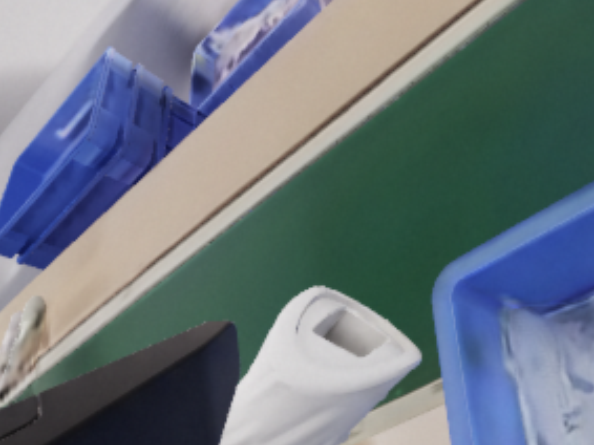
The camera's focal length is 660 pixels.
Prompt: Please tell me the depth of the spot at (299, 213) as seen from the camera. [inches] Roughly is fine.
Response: 35 in

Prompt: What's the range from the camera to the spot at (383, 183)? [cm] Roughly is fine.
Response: 77 cm

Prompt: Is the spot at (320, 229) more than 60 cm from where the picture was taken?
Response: Yes

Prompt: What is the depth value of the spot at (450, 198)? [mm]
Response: 665 mm

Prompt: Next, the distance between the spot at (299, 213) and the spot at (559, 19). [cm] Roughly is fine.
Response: 41 cm

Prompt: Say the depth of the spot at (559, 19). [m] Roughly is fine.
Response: 0.65 m

